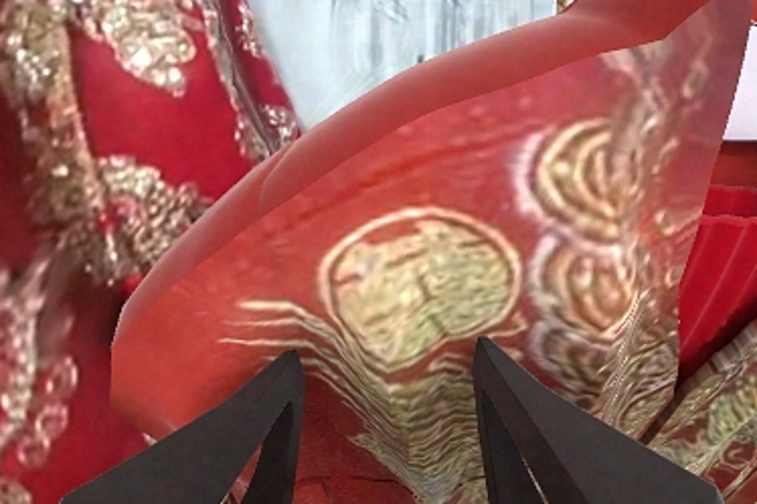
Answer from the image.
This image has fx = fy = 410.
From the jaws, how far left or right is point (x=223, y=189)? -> Left: 7 cm
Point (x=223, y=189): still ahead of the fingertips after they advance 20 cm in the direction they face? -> No
